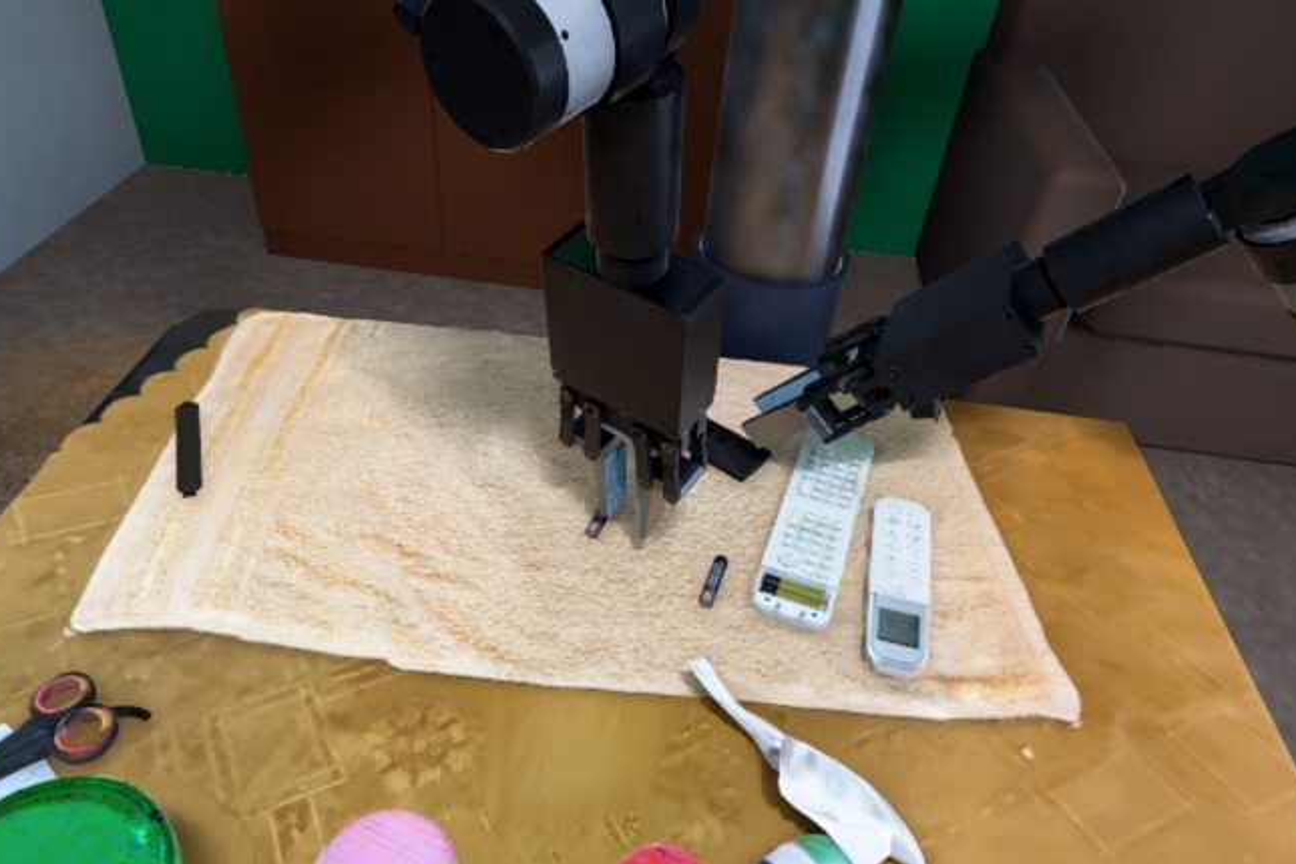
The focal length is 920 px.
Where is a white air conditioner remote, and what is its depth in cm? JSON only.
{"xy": [889, 587], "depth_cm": 63.1}
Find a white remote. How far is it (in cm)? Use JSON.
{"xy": [834, 477], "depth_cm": 71.8}
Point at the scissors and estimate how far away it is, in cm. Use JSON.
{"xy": [39, 734], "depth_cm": 52.1}
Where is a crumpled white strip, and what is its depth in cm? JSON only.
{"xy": [846, 810], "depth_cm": 49.4}
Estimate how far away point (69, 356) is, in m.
2.097
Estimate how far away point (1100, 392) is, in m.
1.977
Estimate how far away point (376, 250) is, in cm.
244.2
